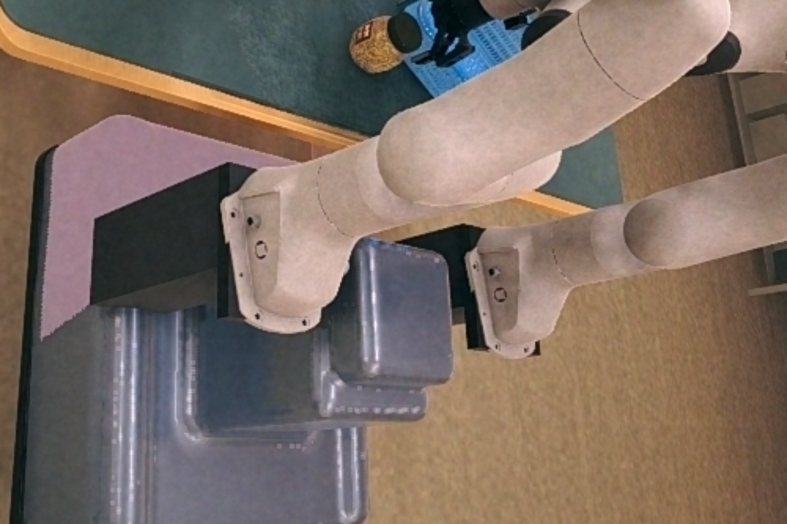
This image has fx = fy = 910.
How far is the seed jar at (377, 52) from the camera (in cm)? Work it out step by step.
Physical size ≈ 8.3 cm
Edges: (365, 22), (385, 70)
Size in the image = √((385 - 365)² + (70 - 22)²) = 52 px
Distance from the camera = focal length · physical size / size in the image = 910 · 8.3 / 52 = 145.3 cm
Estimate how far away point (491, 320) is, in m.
1.481
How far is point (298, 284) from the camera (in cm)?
113.1
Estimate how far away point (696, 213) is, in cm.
122.2
